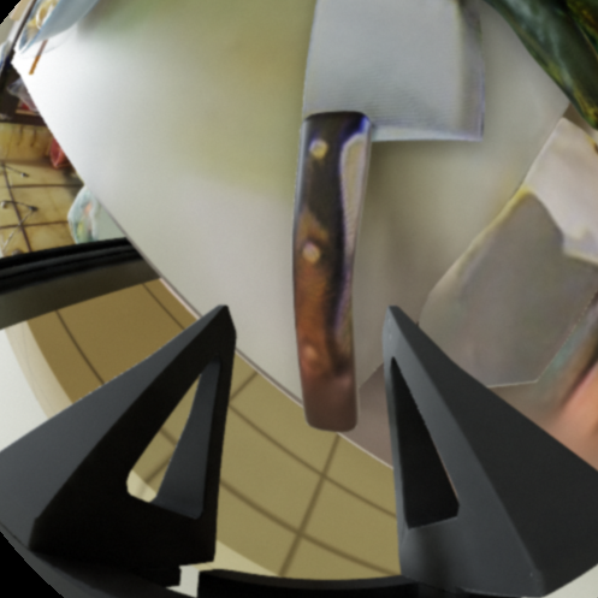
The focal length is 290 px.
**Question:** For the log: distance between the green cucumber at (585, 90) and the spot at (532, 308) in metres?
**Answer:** Around 0.106 meters.

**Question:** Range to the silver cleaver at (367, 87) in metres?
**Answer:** Around 0.095 meters.

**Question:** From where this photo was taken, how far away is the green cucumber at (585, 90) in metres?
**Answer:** Around 0.053 meters.

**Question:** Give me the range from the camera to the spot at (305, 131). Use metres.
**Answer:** Around 0.099 meters.

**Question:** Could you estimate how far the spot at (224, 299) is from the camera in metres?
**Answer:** Around 0.162 meters.

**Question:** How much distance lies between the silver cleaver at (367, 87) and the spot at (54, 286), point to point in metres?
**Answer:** Around 0.691 meters.

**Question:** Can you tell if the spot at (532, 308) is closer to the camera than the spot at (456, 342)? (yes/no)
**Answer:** Yes.

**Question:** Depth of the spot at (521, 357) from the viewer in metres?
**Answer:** Around 0.105 meters.

